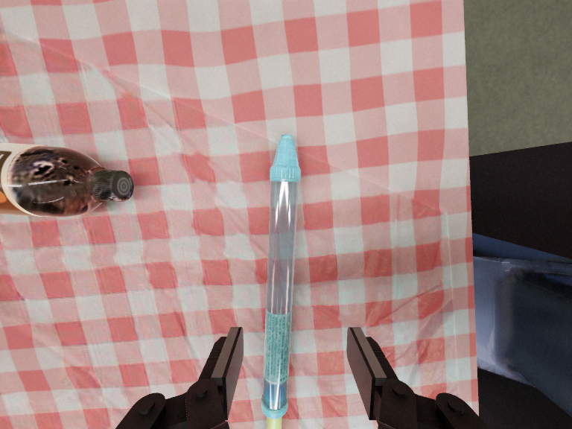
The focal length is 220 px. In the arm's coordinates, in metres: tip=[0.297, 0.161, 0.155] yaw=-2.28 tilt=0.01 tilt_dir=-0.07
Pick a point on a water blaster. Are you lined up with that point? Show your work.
Water blaster: at (280, 223)
Spot straight below the gripper: (292, 276)
Gap right in the picture ≈ -0.011 m
Gap up in the picture ≈ 0.058 m
Picture right, in the arm's axes = (cos(yaw), sin(yaw)) = (cos(-2.28), sin(-2.28)) = (-0.651, -0.759)
Picture up, in the arm's axes = (-sin(yaw), cos(yaw)) = (0.759, -0.651)
Move = gap right × picture right + gap up × picture up = -0.011 × (-0.651, -0.759) + 0.058 × (0.759, -0.651) = (0.051, -0.029) m
Target = tip + move = (0.297, 0.161) + (0.051, -0.029) = (0.348, 0.132) m
Length of the move = √(0.051² + (-0.029)²) = 0.059 m
Lined up (within 0.02 m)? 0.059 ≥ 0.02, so no
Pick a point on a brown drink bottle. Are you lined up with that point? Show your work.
Brown drink bottle: at (64, 195)
Spot straight below the gripper: (292, 276)
Gap right in the picture ≈ -0.191 m
Gap up in the picture ≈ 0.085 m
Picture right, in the arm's axes = (cos(yaw), sin(yaw)) = (cos(-2.28), sin(-2.28)) = (-0.651, -0.759)
Picture up, in the arm's axes = (-sin(yaw), cos(yaw)) = (0.759, -0.651)
Move = gap right × picture right + gap up × picture up = -0.191 × (-0.651, -0.759) + 0.085 × (0.759, -0.651) = (0.189, 0.090) m
Target = tip + move = (0.297, 0.161) + (0.189, 0.090) = (0.486, 0.251) m
Length of the move = √(0.189² + 0.090²) = 0.209 m
Lined up (within 0.02 m)? 0.209 ≥ 0.02, so no
